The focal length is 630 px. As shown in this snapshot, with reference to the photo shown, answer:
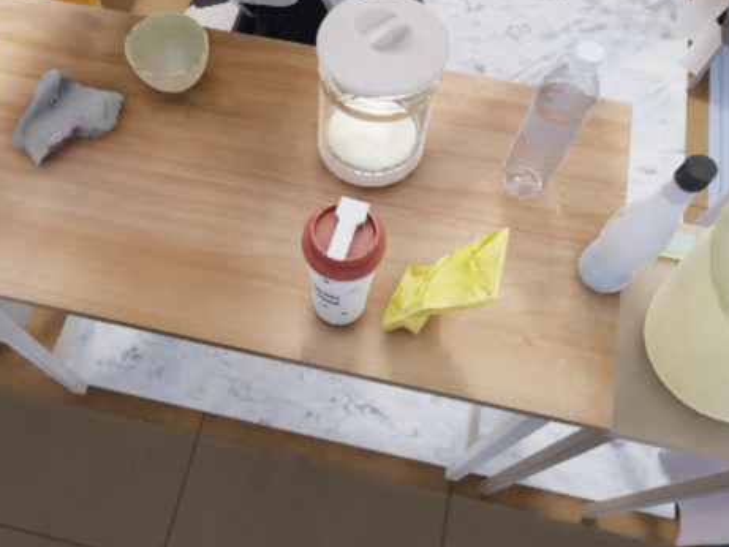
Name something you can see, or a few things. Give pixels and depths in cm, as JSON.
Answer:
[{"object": "pale green bowl", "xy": [160, 59], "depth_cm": 92.6}, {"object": "clear plastic bottle", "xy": [533, 149], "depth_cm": 78.5}, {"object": "clear glass container", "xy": [367, 139], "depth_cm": 78.2}]

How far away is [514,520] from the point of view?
139.1 centimetres

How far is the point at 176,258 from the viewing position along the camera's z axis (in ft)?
2.631

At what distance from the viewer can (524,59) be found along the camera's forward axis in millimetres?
1979

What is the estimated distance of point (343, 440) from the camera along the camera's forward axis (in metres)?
1.429

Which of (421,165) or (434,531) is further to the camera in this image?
(434,531)

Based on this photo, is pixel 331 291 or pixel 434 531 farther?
pixel 434 531

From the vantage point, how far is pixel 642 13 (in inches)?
82.30

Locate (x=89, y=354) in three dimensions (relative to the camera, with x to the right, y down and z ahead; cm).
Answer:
(-68.1, 20.3, 147.2)

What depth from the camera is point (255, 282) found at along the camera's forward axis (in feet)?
2.609

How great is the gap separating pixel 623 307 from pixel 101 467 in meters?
1.153

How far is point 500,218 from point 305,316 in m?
0.295

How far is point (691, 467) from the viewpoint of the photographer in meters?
1.348

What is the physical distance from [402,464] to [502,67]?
1.215 m

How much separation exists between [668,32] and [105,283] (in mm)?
1929

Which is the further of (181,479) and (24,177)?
(181,479)

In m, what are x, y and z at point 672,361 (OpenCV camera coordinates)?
(0.348, 0.104, 0.738)

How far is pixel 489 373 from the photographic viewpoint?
76.4 cm
